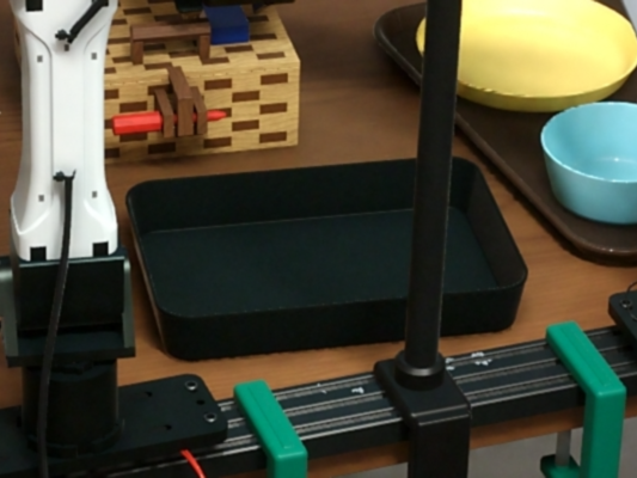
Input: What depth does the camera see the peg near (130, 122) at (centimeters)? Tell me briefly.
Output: Roughly 234cm from the viewpoint.
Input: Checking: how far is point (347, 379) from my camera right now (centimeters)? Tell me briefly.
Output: Around 213cm.
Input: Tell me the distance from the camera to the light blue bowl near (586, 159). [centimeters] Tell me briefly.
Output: 240cm, roughly.
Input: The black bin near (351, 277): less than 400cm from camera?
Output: yes
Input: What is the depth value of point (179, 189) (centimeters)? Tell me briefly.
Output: 230cm from the camera.
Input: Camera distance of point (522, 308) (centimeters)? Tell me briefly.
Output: It's roughly 224cm from the lens.
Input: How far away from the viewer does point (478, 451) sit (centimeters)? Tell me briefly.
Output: 321cm.
